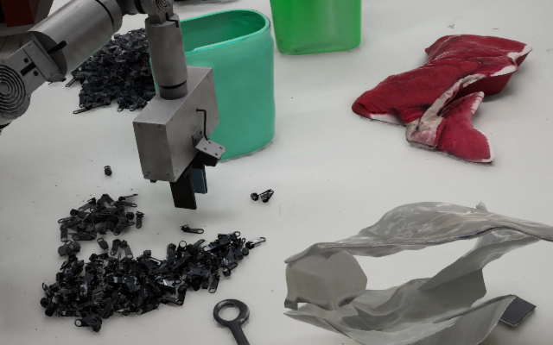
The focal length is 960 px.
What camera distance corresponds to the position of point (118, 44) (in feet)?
5.907

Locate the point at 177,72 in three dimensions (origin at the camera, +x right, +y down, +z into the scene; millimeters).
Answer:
(-120, -122, 1162)

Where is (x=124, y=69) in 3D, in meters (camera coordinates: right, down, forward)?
(-0.267, -0.182, 1.680)

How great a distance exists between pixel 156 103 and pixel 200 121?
0.251 feet

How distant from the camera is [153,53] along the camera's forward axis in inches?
45.34

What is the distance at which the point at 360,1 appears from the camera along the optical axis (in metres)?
1.689

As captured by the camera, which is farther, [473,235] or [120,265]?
[120,265]

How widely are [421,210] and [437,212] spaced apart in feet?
0.063

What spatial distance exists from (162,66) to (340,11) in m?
0.595

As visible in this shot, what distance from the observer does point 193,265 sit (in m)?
1.207

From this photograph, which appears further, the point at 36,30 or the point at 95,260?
the point at 95,260

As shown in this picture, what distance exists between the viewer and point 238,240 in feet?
4.053

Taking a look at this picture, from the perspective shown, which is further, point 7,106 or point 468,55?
point 468,55

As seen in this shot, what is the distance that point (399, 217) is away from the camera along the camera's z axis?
100.7cm

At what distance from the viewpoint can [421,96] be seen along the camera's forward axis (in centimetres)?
147.0

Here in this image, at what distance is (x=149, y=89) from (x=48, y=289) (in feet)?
1.695

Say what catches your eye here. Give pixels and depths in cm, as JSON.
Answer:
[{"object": "red cloth rag", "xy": [476, 74], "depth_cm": 147.1}]

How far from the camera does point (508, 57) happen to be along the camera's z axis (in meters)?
1.524
